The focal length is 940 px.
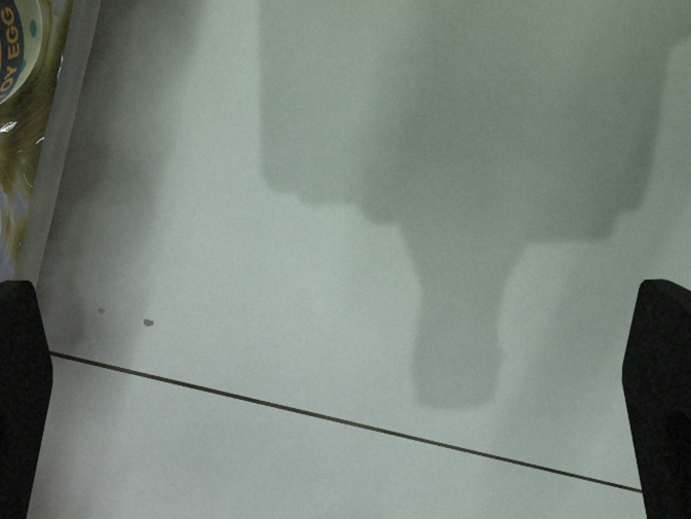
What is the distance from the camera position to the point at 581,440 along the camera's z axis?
356 mm

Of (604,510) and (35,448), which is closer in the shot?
(35,448)

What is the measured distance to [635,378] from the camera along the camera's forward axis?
0.339ft

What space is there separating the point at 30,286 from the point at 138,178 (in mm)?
200

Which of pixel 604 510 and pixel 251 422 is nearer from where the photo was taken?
pixel 251 422

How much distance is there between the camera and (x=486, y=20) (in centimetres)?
28.4

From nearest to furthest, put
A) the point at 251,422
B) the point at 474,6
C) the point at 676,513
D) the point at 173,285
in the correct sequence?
the point at 676,513
the point at 474,6
the point at 173,285
the point at 251,422

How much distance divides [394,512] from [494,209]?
0.130 meters

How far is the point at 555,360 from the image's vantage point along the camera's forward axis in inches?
13.35

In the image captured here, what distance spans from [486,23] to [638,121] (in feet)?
0.201

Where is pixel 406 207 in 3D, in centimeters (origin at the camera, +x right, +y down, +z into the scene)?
(2.0, -1.7, 30.8)

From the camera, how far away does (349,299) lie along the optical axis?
321mm

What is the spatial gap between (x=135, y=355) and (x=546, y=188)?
151mm

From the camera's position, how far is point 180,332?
321 millimetres

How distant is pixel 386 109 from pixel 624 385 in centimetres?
19.7

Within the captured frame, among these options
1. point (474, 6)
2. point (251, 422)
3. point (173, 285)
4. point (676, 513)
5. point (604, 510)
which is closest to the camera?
point (676, 513)

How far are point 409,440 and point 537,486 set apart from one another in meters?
0.057

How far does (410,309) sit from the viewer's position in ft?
1.066

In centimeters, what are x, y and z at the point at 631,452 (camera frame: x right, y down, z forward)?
(11.1, 7.5, 36.0)

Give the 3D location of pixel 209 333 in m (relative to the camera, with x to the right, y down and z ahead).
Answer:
(-0.047, 0.025, 0.322)

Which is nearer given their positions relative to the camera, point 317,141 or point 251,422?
point 317,141

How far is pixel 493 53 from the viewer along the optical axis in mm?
289

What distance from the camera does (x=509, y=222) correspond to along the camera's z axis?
31.4 cm
